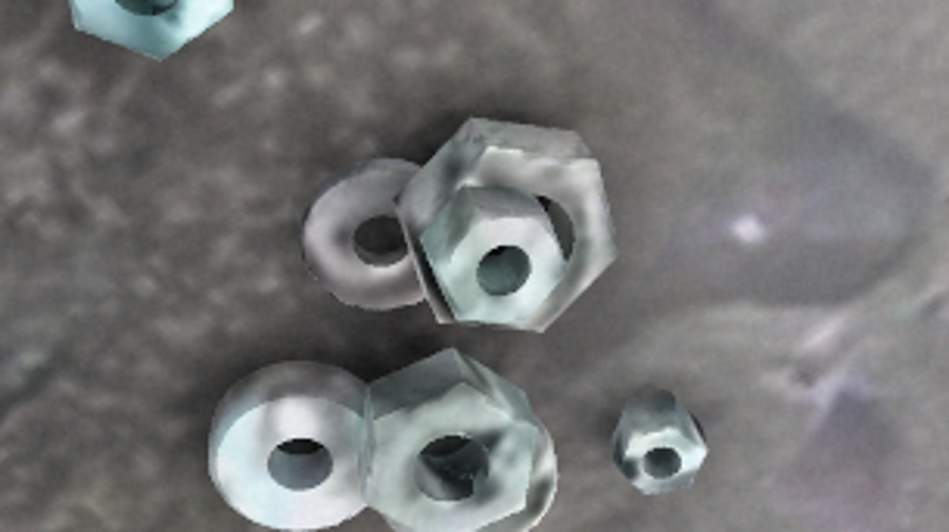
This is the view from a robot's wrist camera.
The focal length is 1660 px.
Prompt: For the hex nut at pixel (412,486), is its width over 1 centimeter? Write 1 for yes and 0 for no.
Response: 1

Prompt: What's the washer at pixel (309,384)'s width? (Unit: cm)
Response: 1.8 centimeters

Prompt: Could you work out the distance between the hex nut at pixel (412,486) and the washer at pixel (309,384)? (Unit: cm)
Response: 1.7 centimeters

